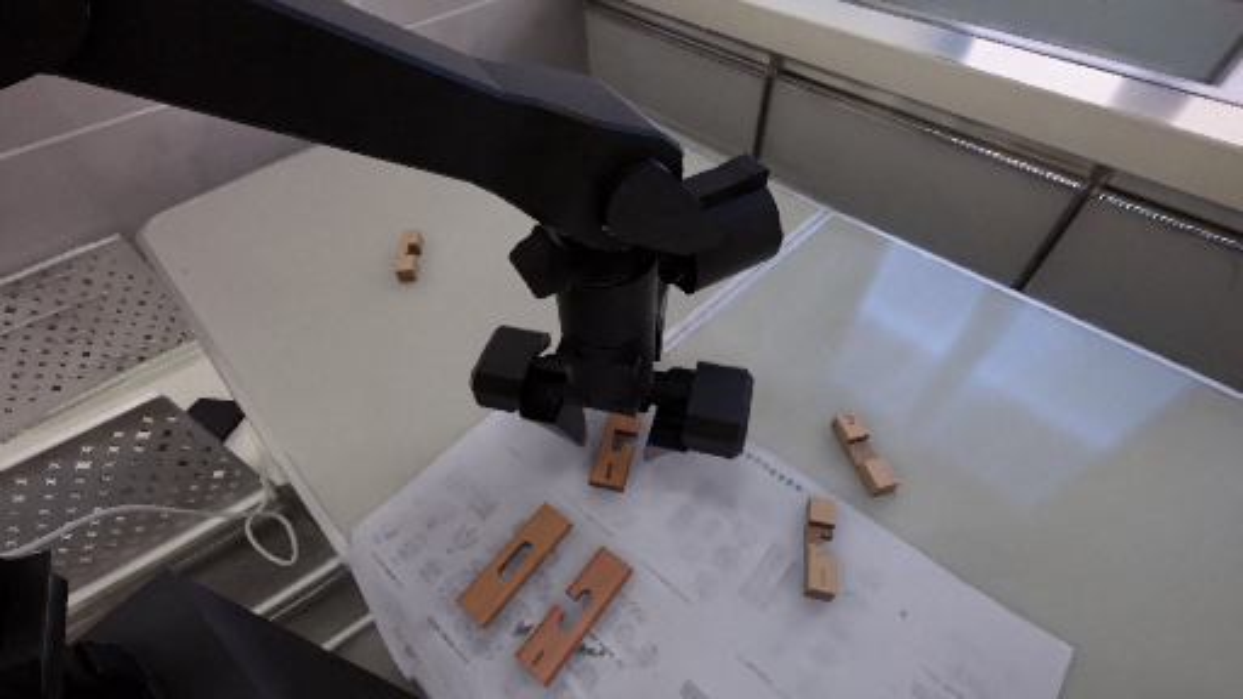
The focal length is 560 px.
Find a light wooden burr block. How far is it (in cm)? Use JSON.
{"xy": [875, 479], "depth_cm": 41.5}
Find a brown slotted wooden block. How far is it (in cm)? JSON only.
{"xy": [608, 459], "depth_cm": 44.0}
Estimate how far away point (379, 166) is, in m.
0.743
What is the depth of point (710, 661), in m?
0.356
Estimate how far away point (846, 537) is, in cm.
40.4
